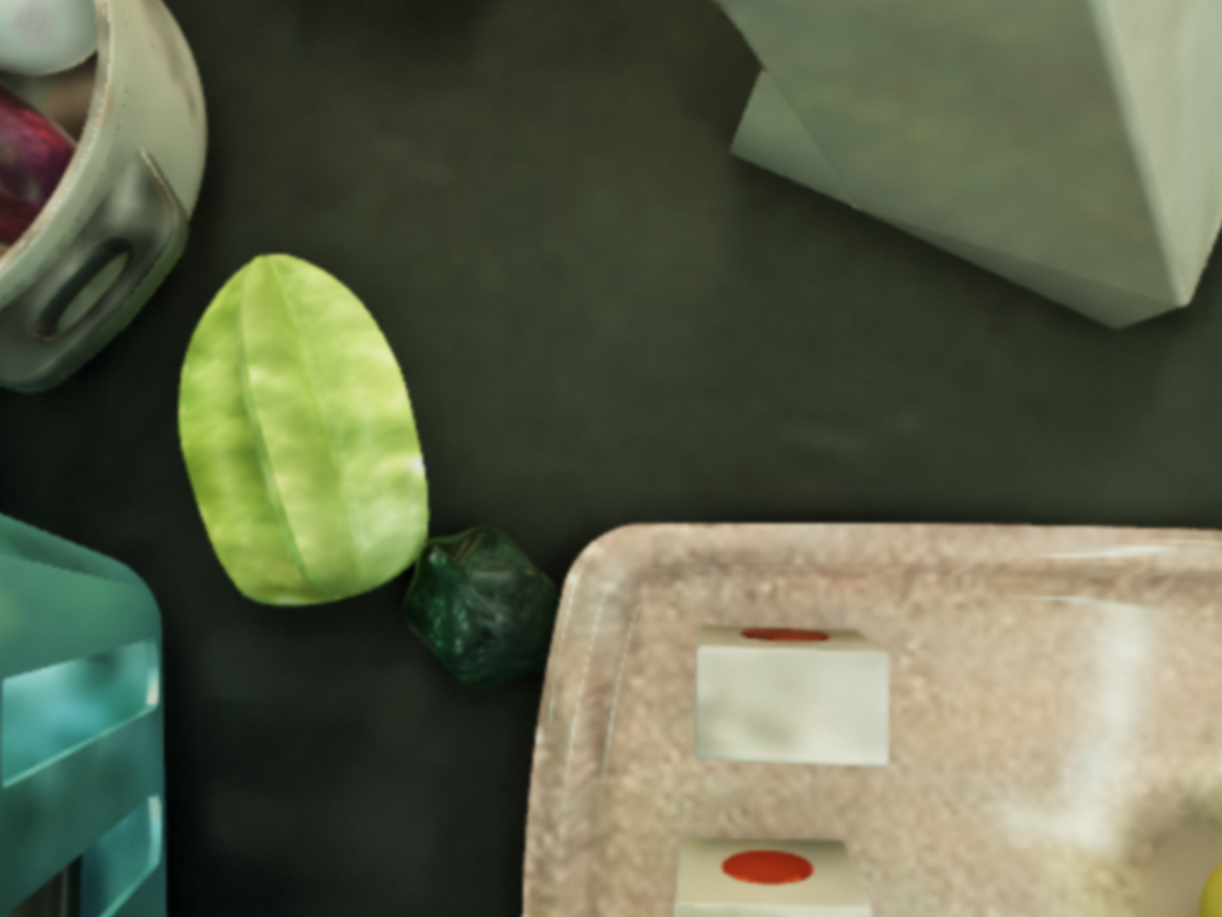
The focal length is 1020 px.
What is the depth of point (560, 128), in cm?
24.4
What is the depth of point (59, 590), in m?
0.172
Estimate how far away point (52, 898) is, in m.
0.214
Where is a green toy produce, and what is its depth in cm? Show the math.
Pixel: (296, 534)
Opposite edges: (249, 263), (344, 596)
Size in the image = sqrt((344 - 249)**2 + (596 - 263)**2) = 346 px
Physical size ~ 7.1 cm
Distance from the camera = focal length * physical size / size in the image = 1020 * 7.1 / 346 = 20.9 cm
